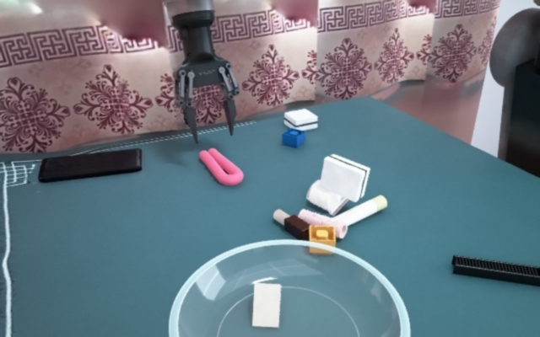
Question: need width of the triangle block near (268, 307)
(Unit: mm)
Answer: 28

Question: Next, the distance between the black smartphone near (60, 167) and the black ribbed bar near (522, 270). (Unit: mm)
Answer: 698

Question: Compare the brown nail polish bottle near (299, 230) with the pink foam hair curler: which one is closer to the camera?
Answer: brown nail polish bottle

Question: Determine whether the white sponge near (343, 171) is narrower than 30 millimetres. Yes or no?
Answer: no

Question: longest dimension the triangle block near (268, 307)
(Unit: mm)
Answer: 43

